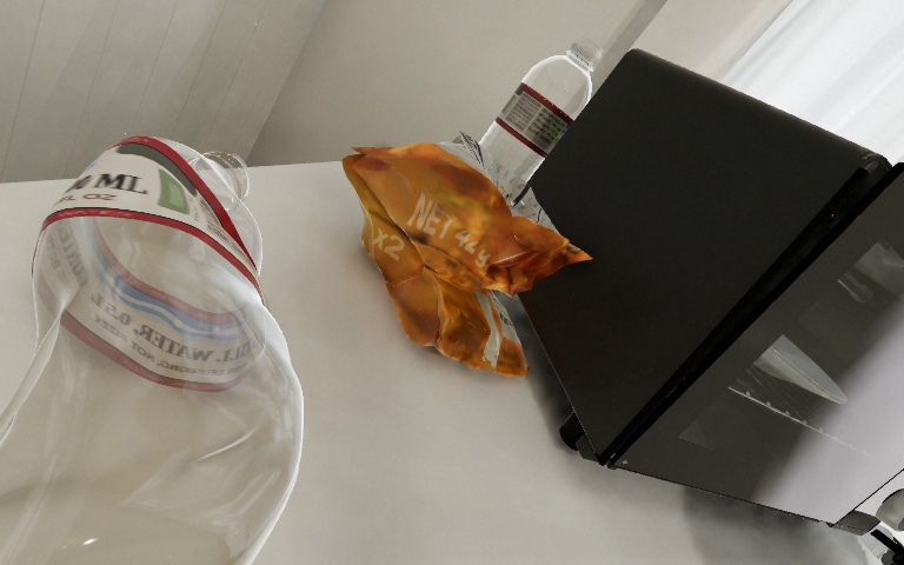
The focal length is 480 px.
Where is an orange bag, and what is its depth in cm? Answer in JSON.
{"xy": [458, 228], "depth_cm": 25.5}
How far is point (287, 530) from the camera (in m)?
0.152
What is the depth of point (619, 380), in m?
0.256
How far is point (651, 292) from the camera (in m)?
0.260
